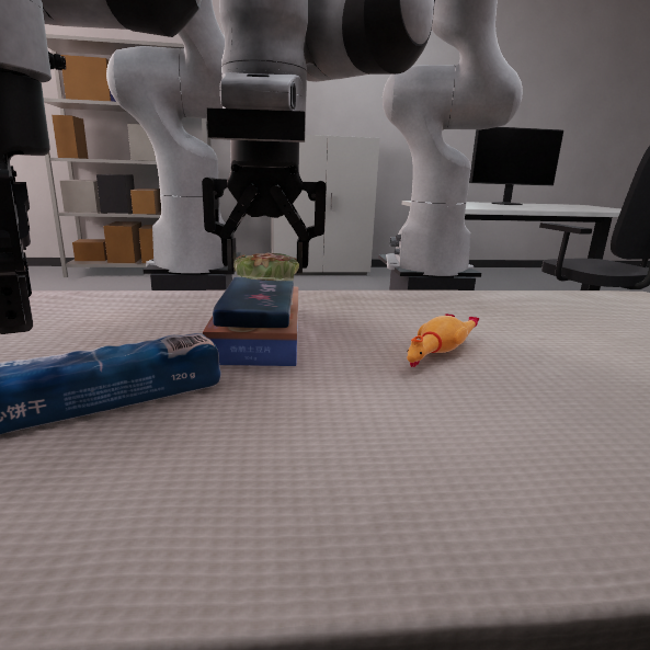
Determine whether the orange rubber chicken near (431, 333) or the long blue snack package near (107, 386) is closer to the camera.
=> the long blue snack package
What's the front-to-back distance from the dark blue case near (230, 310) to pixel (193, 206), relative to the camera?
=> approximately 37.7 cm
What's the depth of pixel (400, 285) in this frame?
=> approximately 97.3 cm
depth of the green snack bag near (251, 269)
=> approximately 51.5 cm
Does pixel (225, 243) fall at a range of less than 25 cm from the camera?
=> nope
